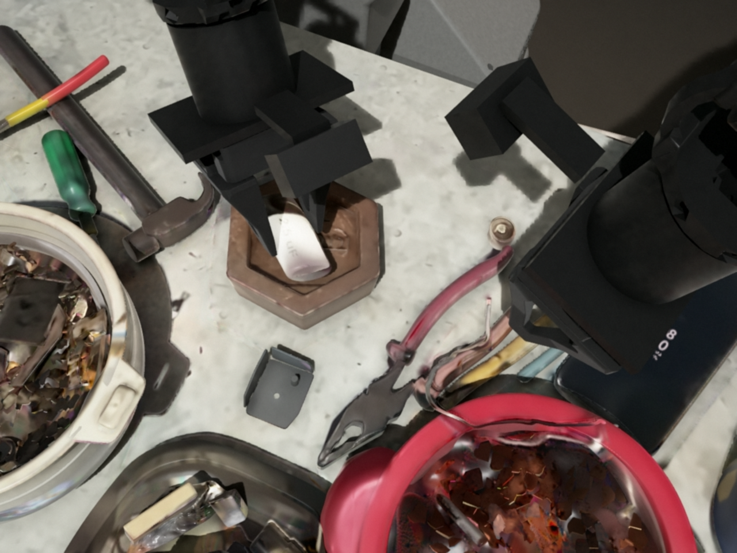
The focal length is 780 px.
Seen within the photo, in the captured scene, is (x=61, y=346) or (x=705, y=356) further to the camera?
(x=705, y=356)

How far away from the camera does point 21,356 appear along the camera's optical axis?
47.5 centimetres

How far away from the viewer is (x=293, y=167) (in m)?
0.36

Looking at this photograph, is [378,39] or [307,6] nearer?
[307,6]

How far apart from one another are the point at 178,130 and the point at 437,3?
2.473 ft

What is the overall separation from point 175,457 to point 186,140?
19.1cm

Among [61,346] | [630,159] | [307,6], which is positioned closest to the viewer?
[630,159]

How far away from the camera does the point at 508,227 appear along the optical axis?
1.878 feet

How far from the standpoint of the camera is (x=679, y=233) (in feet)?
0.97

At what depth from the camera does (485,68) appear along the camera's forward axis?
3.681 feet

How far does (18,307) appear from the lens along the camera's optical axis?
48.0cm

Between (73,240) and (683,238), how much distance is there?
1.137 feet

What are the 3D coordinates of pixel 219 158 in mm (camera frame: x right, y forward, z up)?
(-80, 422, 64)

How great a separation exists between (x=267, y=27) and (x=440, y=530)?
0.934 ft

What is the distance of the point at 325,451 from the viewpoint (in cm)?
48.9

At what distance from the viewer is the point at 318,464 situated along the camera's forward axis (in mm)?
485

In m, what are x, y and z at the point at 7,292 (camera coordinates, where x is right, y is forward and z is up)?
(-0.225, 0.490, -0.010)
